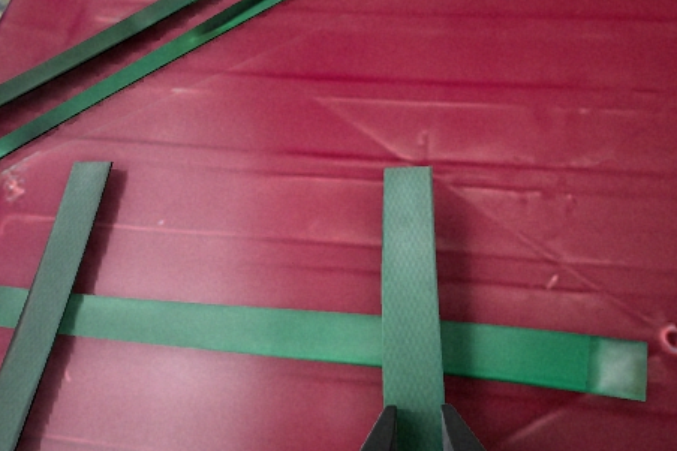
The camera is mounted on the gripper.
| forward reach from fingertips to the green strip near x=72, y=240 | 5 centimeters |
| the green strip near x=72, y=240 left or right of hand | Left |
